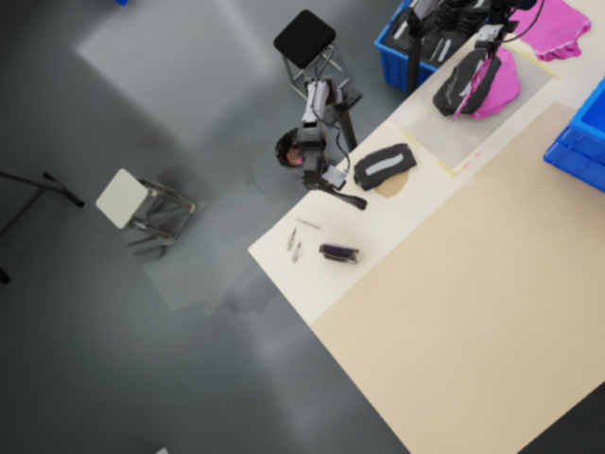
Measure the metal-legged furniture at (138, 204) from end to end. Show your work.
Real size ≈ 56.1 cm
Edge pixels: (108, 184), (178, 230)
Size in pixels = √((178 − 108)² + (230 − 184)²) = 84 px
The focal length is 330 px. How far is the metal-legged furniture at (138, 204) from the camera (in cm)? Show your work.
Depth = focal length × real size / size in pixels = 330 × 56.1 / 84 = 220.4 cm
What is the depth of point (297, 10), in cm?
258.6
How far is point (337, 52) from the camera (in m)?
2.095
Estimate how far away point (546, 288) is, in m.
1.182
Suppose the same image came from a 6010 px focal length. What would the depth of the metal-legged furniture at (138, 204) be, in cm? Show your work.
Depth = focal length × real size / size in pixels = 6010 × 56.1 / 84 = 4013.8 cm
